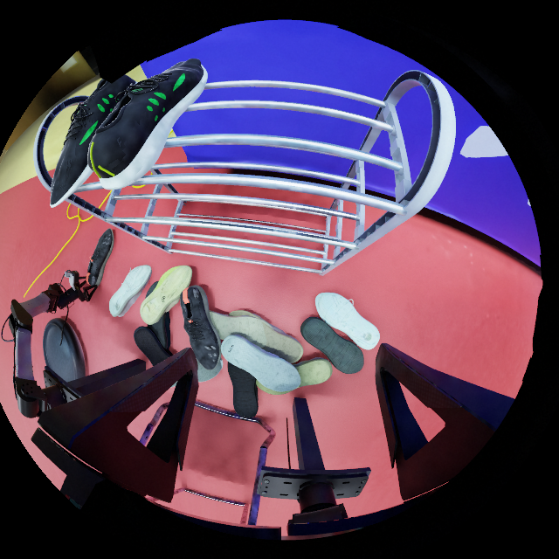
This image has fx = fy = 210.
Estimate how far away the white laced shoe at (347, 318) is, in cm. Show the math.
Physical size ≈ 8.4 cm
Edge pixels: (339, 329), (355, 309)
Size in the image = sqrt((355 - 339)^2 + (329 - 309)^2) = 26 px
Depth = focal length * physical size / size in the image = 210 * 8.4 / 26 = 67.8 cm
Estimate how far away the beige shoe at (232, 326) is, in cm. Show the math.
Physical size ≈ 17.2 cm
Edge pixels: (212, 322), (264, 333)
Size in the image = sqrt((264 - 212)^2 + (333 - 322)^2) = 53 px
Depth = focal length * physical size / size in the image = 210 * 17.2 / 53 = 68.2 cm
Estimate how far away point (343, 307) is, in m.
0.658
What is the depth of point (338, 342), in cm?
63.9
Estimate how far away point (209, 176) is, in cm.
19.5
